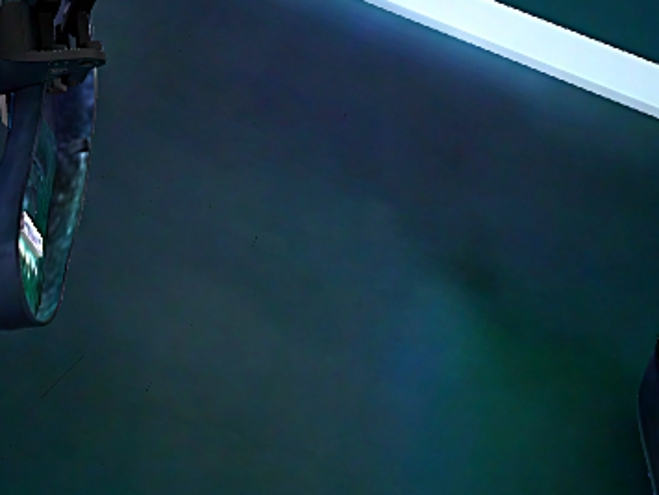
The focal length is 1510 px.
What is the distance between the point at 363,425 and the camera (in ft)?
1.946

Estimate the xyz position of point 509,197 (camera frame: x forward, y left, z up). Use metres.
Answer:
(0.685, -0.082, 0.023)

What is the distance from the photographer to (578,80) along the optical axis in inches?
29.13

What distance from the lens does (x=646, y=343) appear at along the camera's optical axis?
2.095 ft

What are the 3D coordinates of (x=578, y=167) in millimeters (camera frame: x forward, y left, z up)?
(703, -116, 37)

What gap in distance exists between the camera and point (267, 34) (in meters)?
0.738

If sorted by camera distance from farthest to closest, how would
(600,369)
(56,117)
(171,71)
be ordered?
(171,71) → (600,369) → (56,117)

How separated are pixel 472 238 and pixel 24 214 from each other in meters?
0.260

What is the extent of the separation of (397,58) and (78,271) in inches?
8.10

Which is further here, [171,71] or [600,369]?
[171,71]

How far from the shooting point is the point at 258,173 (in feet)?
2.216

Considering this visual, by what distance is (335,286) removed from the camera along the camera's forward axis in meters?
0.638

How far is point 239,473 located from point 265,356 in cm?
5.6

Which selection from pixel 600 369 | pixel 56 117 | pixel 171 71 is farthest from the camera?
pixel 171 71

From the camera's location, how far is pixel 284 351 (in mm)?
612

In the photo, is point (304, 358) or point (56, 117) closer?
point (56, 117)

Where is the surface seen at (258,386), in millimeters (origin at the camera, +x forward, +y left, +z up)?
(599, 28, -55)

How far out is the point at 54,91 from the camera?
1.632 feet

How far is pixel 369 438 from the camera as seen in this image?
0.589 meters

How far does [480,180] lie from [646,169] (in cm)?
8.2

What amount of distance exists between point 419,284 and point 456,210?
49 mm

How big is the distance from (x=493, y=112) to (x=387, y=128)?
5.5 cm

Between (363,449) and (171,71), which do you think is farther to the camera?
(171,71)
